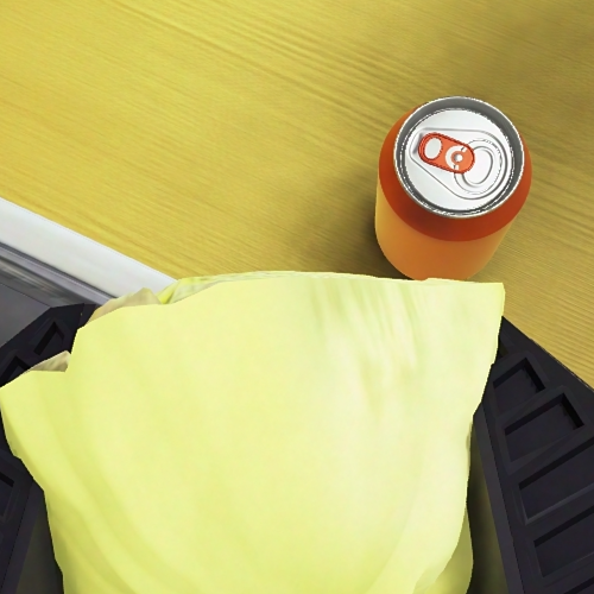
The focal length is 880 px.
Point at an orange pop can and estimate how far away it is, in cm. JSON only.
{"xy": [469, 150], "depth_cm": 37.3}
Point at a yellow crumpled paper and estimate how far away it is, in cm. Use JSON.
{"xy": [292, 478], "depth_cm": 6.3}
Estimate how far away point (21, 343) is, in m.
0.082
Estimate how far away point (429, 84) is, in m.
0.505
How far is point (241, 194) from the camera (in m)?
0.492
